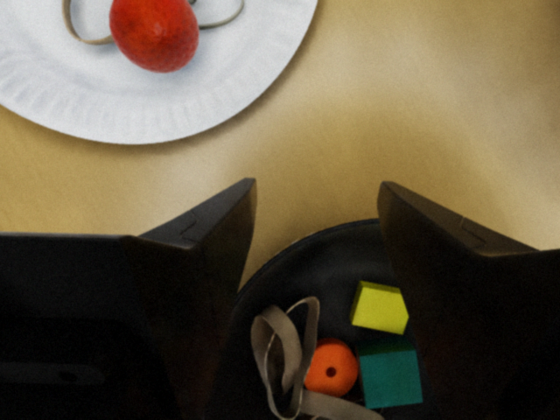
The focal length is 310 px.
What's the distance to the teal block at (401,381) from the camera position?
~0.177 m

Could you work out the distance between the rubber band at (104,41) and the yellow block at (386,307)?
~0.227 m

In the actual world, the surface at (456,52) is how far from the surface at (406,116)?
~0.051 m

I need to know: is the surface at (406,116) over 0.3 m from the camera? True or false?
false

If I drew a straight line from the surface at (134,24) to the teal block at (401,381), how long would it be?
~0.234 m

depth from camera for the rubber band at (104,41)
~0.179 m

